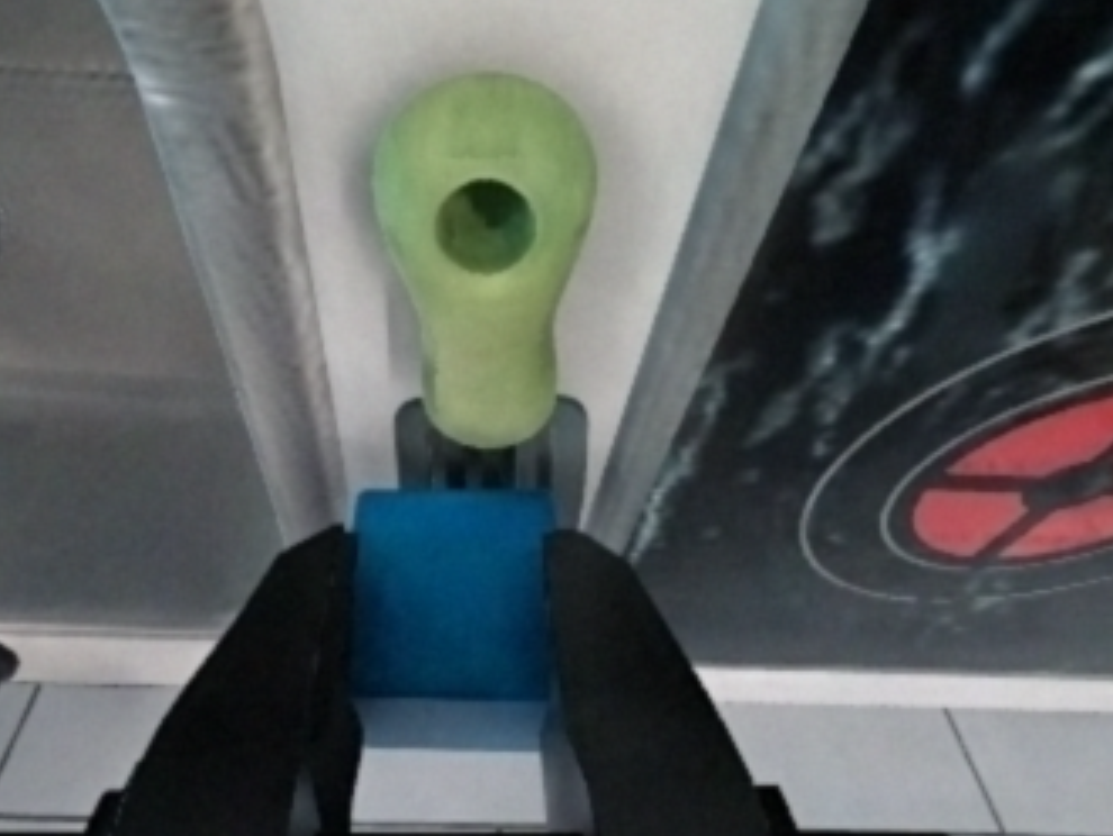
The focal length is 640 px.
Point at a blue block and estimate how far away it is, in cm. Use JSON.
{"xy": [433, 581], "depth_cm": 8.6}
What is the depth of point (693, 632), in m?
0.162
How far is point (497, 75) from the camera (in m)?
0.060
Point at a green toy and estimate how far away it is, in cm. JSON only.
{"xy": [463, 230], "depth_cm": 6.6}
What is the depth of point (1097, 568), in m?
0.136
